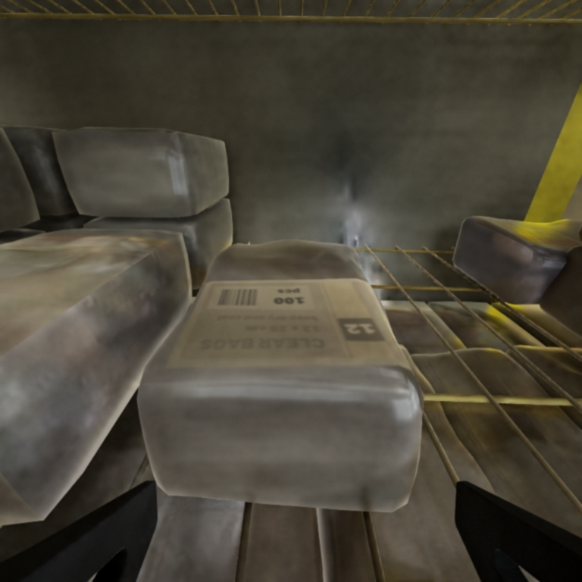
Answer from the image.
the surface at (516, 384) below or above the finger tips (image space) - Above
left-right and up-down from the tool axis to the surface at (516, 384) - 8.7 inches right, 1.8 inches down
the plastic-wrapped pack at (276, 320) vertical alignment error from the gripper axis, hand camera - 1.8 inches up
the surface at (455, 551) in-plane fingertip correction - 3.5 inches right, 3.5 inches down
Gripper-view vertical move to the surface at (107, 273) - Up
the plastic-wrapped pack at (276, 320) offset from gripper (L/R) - 0.4 inches left
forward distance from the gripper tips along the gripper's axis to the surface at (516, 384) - 7.2 inches
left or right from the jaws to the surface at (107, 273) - Left
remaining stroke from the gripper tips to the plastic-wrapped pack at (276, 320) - 1.6 inches
